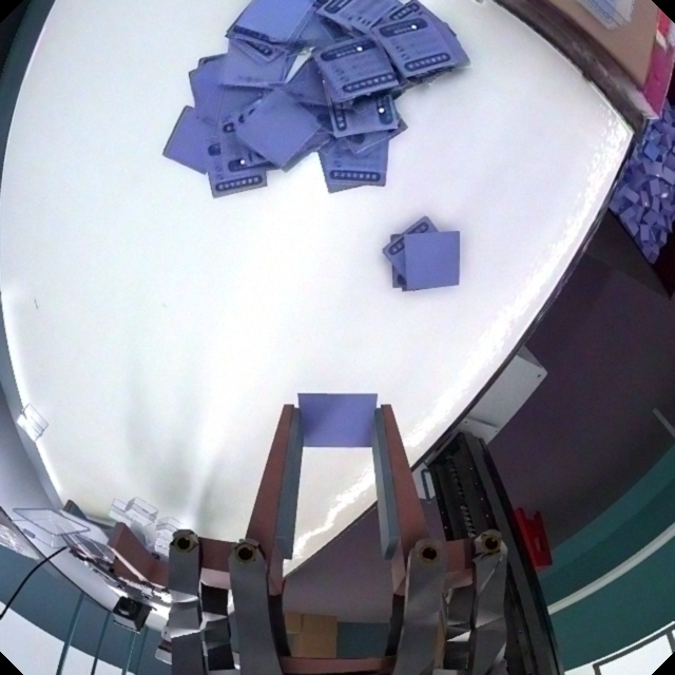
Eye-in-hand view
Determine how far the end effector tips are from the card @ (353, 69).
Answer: about 165 millimeters
